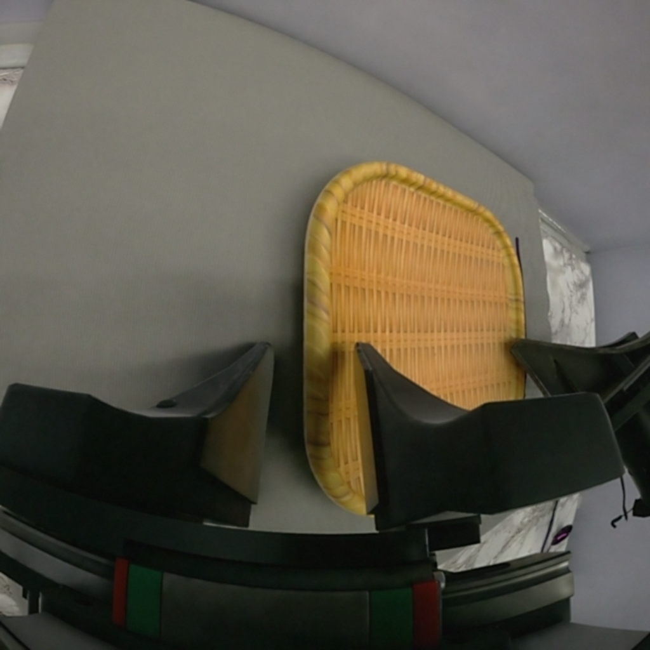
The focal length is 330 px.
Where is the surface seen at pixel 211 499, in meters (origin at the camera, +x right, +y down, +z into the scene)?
(-0.028, 0.044, 0.072)

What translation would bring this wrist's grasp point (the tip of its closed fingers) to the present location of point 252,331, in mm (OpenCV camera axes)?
(-27, -2, 11)

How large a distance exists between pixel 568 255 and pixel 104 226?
0.556m

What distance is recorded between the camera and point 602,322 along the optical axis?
51.4cm

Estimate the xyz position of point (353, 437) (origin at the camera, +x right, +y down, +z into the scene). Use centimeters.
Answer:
(1.4, 5.6, 16.0)

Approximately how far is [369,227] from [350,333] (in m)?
0.058

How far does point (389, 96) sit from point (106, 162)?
7.62 inches

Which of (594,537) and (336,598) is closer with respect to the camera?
(336,598)

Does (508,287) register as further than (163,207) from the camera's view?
Yes

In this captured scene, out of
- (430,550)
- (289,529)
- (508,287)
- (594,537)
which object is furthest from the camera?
(594,537)

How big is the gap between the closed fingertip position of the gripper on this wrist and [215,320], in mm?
43

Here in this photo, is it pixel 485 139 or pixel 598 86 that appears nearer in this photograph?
pixel 598 86

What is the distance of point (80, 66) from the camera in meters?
0.095

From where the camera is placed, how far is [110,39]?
98 millimetres

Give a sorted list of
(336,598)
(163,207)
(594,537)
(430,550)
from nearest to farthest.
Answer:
(336,598), (430,550), (163,207), (594,537)

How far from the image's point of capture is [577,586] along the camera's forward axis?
44.2cm

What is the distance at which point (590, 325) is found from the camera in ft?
1.535

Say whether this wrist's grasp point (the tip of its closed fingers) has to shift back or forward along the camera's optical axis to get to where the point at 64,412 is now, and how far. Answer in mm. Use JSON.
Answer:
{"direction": "back", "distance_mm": 109}

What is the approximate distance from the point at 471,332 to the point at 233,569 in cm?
23.5

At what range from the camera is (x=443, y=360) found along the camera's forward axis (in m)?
0.213

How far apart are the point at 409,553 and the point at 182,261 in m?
0.140

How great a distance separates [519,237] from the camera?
295 millimetres

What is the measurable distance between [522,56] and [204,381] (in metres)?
0.263

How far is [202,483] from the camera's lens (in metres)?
0.068

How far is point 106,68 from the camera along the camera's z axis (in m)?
0.104

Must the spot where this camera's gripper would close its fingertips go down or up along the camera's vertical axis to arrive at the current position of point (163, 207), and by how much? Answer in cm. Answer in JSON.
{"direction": "up", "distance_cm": 5.7}

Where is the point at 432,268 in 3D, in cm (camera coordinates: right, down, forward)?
(7.0, -3.6, 20.7)
